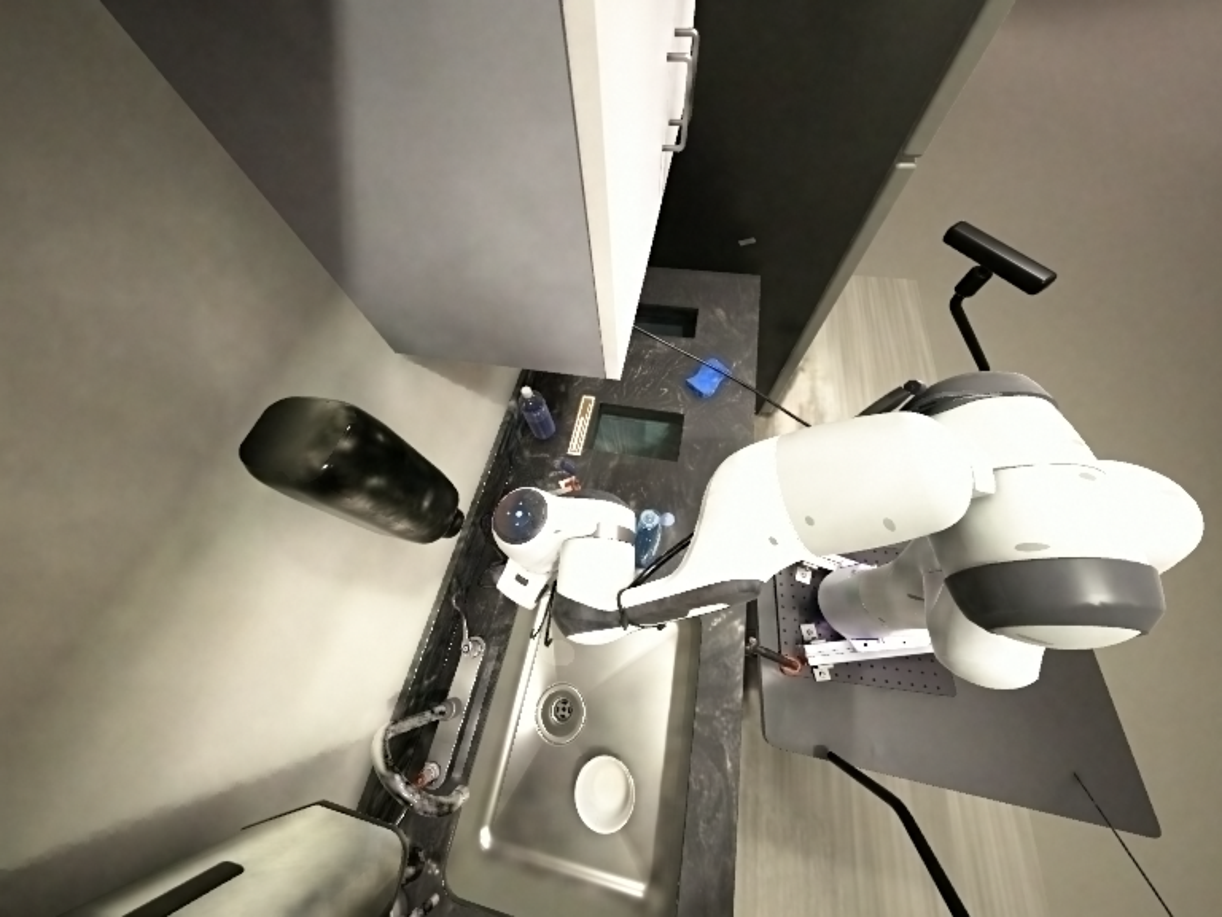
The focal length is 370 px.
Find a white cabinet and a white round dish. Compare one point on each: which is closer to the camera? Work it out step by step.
White cabinet: at (607, 109), depth ≈ 25.1 cm
White round dish: at (603, 815), depth ≈ 75.5 cm
Comparison: 25.1 < 75.5
Closer: white cabinet
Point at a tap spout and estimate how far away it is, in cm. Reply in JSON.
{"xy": [381, 750], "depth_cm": 47.7}
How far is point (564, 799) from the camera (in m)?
0.781
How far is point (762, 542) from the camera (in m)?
0.309
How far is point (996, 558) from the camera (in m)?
0.259
